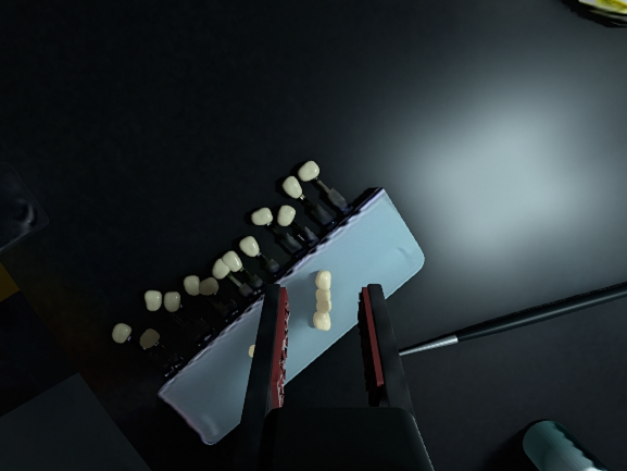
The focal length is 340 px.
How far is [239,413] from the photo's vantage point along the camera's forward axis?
0.175m

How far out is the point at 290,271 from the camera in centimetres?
16.5

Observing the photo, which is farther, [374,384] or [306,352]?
[306,352]

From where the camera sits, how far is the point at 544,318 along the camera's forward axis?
17.0cm

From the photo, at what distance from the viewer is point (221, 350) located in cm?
17.1

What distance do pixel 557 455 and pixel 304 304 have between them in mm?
142

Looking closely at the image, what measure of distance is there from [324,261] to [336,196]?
1.24 inches

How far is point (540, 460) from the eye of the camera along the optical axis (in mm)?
169

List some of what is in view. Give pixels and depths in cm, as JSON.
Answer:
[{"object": "white shade guide tray", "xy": [391, 258], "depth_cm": 16.4}, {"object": "small bottle", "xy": [550, 447], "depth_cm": 16.8}, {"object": "ivory dental bridge", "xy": [320, 319], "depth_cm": 16.2}]

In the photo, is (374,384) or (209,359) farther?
(209,359)

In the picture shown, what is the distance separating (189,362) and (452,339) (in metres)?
0.134

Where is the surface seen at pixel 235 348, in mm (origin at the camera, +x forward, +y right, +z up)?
(170, -39, -57)

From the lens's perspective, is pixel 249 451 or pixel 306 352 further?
pixel 306 352

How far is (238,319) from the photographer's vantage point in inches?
6.63

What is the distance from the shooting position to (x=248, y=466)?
0.265ft

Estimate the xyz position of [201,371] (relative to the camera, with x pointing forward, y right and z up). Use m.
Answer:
(0.172, -0.057, -0.069)

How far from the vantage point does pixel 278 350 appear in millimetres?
107
